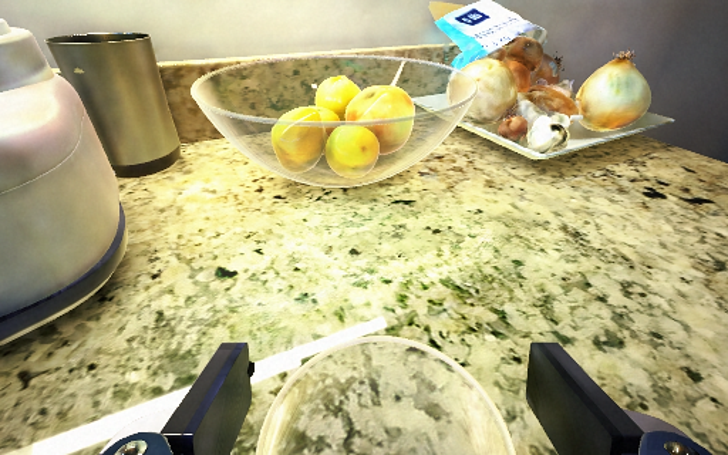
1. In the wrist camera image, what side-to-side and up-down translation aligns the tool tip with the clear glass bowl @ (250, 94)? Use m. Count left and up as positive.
0.150, 0.133
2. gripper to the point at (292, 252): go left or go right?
left
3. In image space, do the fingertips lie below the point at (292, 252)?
yes
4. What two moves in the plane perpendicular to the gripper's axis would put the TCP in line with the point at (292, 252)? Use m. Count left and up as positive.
0.068, -0.019
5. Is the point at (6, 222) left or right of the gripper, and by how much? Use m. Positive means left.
0.198
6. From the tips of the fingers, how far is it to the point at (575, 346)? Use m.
0.168
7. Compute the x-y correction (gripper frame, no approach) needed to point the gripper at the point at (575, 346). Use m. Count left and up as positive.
-0.127, -0.056
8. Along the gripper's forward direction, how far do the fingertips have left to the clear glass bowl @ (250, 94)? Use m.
0.367
